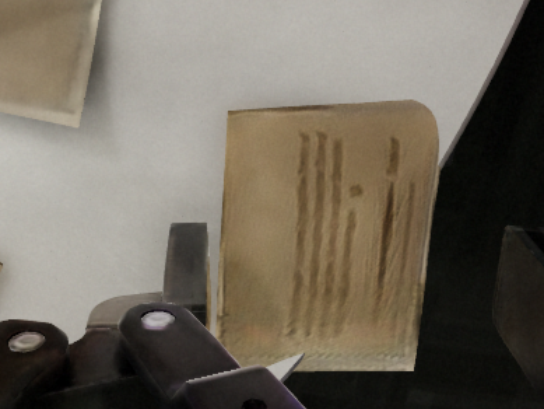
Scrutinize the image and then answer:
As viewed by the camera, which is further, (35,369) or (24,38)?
(24,38)

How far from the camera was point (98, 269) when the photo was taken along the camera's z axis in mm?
184

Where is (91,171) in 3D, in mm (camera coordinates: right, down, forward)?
(-39, -7, 175)

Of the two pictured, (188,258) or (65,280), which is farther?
(65,280)

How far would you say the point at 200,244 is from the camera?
15.0cm

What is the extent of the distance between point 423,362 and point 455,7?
934mm

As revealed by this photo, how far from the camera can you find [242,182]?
0.582 feet

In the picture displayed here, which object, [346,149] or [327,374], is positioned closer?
[346,149]

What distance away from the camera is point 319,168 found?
0.577 ft

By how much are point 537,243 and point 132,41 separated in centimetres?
8.8

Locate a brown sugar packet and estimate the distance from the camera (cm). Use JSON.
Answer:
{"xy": [287, 171], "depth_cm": 17.6}

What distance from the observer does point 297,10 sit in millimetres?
167

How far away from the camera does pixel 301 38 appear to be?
0.169 meters

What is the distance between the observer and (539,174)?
979 millimetres

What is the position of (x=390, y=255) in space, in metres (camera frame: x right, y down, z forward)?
(0.026, 0.011, 0.186)

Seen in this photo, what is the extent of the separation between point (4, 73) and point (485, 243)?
0.903 m

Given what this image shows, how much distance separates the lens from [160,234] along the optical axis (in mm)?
182
